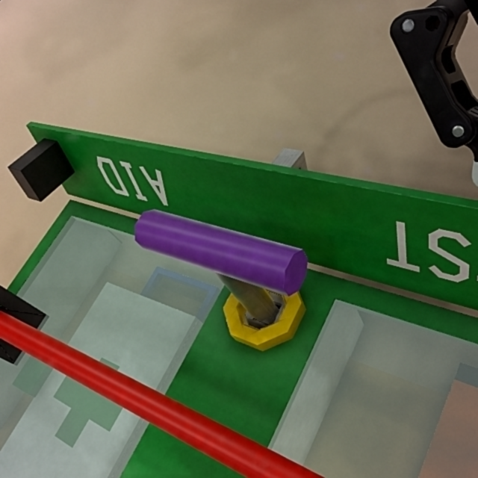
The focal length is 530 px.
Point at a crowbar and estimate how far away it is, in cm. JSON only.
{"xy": [62, 359], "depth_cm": 22.2}
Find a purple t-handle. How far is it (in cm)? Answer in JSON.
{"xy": [281, 268], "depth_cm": 16.7}
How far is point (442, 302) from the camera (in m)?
0.26
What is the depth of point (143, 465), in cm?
21.9
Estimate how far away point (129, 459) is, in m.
0.22
